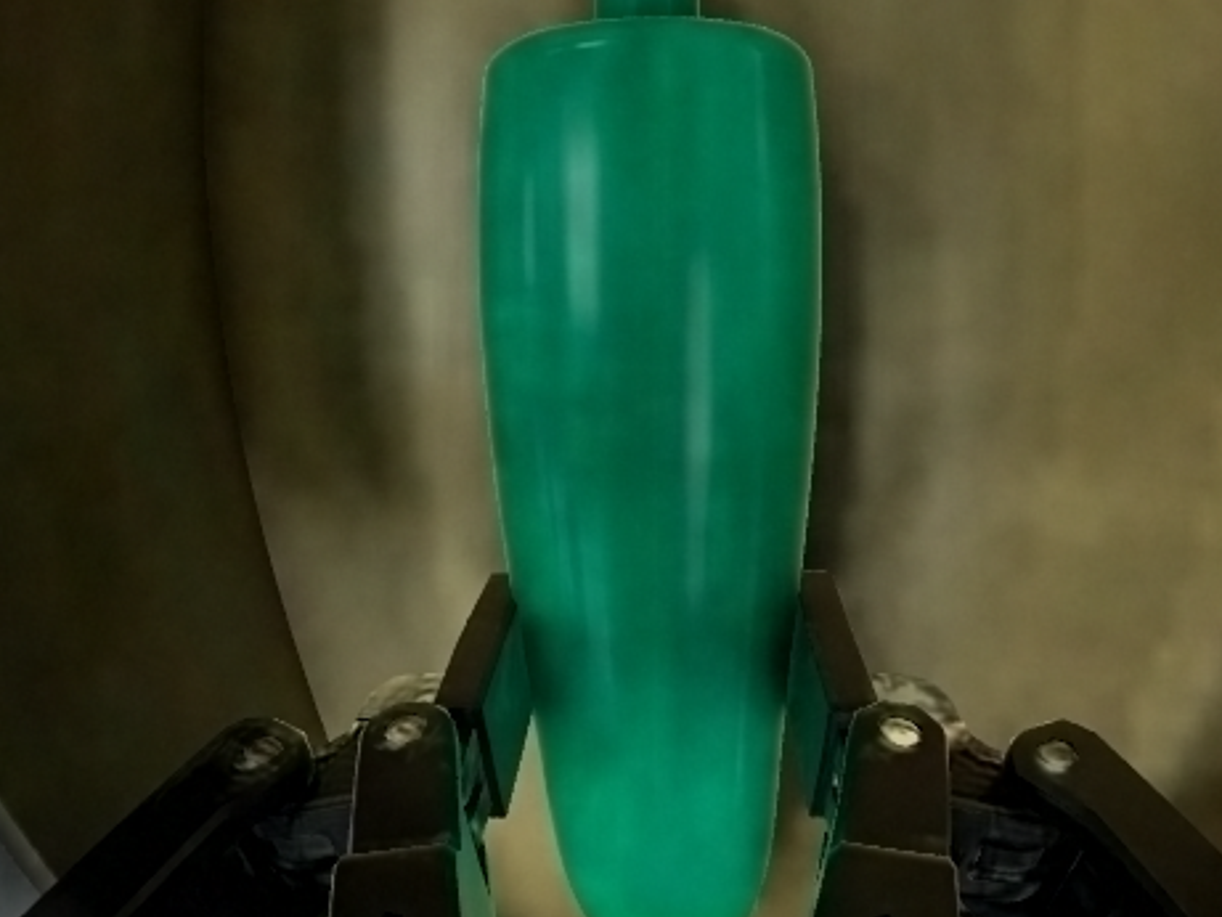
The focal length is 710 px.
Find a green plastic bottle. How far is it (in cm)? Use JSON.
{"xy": [597, 406], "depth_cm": 8.5}
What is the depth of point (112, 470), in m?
0.085
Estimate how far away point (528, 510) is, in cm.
9.4
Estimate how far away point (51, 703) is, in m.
0.069
